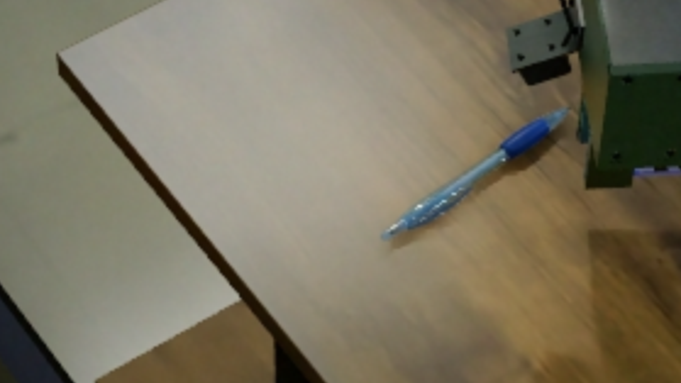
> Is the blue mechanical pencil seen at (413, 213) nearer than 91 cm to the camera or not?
No
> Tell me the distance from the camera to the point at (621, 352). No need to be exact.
139 cm
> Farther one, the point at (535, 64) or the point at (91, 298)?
The point at (91, 298)
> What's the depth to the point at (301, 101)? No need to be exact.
149 cm
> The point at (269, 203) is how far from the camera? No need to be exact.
145 cm
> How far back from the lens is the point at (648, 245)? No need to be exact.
143 cm
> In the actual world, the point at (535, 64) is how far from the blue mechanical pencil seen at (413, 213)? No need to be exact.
14 cm
